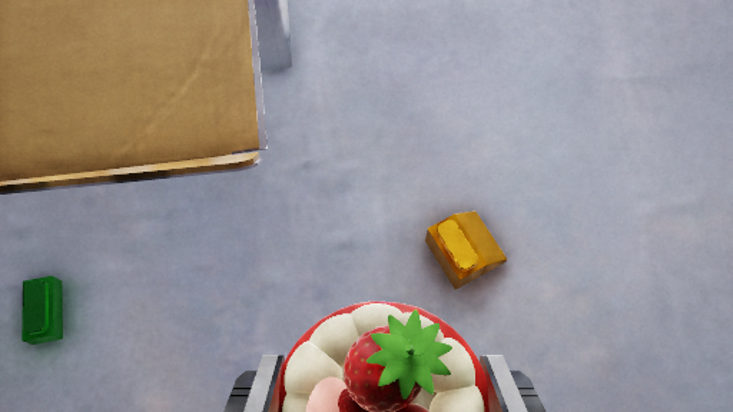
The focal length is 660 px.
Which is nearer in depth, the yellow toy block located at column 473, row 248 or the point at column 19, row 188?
the point at column 19, row 188

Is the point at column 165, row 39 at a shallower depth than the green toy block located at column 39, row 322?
yes

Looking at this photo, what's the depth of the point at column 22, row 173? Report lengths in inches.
roughly 8.4 in

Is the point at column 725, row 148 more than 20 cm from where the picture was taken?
yes

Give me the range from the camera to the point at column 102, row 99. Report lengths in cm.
roughly 21.7 cm

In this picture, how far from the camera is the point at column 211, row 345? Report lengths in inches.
roughly 13.1 in

